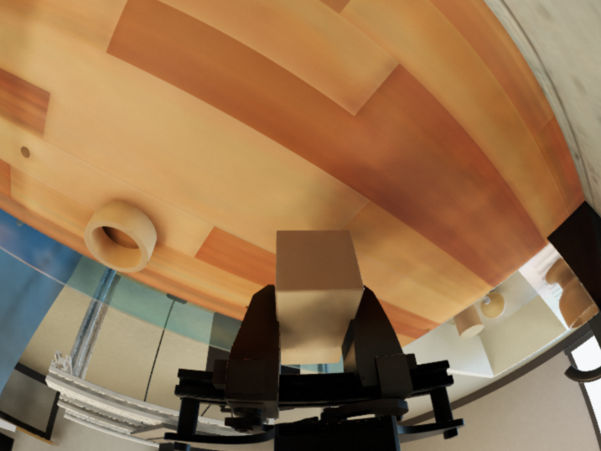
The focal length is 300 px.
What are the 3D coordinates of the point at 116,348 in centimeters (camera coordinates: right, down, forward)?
(-108.6, 74.1, 145.4)

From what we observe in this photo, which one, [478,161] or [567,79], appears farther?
[478,161]

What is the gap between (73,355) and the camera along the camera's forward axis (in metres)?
0.347

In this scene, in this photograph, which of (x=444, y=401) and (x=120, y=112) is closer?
(x=444, y=401)

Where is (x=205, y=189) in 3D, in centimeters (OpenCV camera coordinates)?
(-4.6, -1.8, 14.2)

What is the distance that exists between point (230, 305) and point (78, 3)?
20.4cm

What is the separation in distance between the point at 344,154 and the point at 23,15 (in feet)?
0.557

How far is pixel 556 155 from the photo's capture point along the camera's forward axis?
13.5 cm

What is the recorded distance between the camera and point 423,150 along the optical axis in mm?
134

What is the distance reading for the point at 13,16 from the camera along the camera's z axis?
0.067m

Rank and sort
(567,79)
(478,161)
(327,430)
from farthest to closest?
1. (478,161)
2. (567,79)
3. (327,430)

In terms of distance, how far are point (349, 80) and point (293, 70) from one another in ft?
0.075

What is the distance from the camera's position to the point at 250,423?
80mm

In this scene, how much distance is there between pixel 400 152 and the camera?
0.134m

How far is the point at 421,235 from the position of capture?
0.563 ft

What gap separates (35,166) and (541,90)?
27.8 cm

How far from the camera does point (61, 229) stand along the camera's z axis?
15.3 cm

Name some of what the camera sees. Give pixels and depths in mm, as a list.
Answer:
- pale wooden ring (126, 220): 136 mm
- pale wooden block (309, 319): 105 mm
